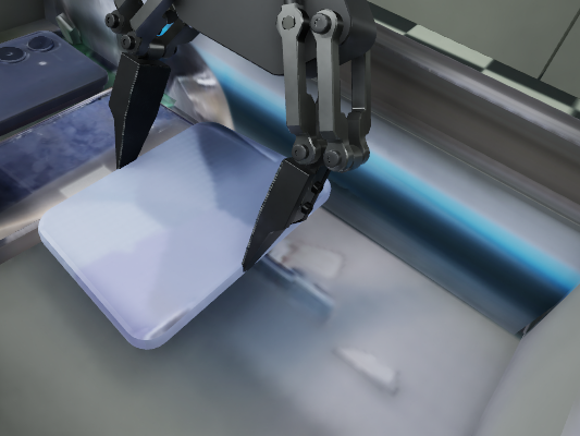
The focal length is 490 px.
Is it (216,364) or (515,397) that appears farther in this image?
(216,364)

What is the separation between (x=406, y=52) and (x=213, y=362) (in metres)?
0.175

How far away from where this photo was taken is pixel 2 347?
0.702 feet

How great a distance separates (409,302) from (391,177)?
68 mm

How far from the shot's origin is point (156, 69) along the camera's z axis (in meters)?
0.227

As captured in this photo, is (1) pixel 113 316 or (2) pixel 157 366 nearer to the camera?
(1) pixel 113 316

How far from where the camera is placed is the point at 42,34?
0.356 metres

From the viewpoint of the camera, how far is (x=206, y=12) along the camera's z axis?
19.4 cm

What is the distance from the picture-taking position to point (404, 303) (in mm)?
266

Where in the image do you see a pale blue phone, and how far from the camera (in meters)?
[157, 276], 0.207 meters

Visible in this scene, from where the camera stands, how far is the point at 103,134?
0.297m

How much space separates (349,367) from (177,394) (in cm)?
8.1

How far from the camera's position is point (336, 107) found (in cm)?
17.1

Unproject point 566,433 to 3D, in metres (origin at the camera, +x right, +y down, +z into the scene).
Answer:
(0.072, 0.056, 0.132)

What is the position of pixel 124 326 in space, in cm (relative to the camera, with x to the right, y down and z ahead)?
(-6.5, 4.3, 19.1)

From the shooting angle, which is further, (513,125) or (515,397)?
(513,125)

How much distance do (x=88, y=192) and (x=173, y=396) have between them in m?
0.103

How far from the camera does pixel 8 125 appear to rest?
293mm
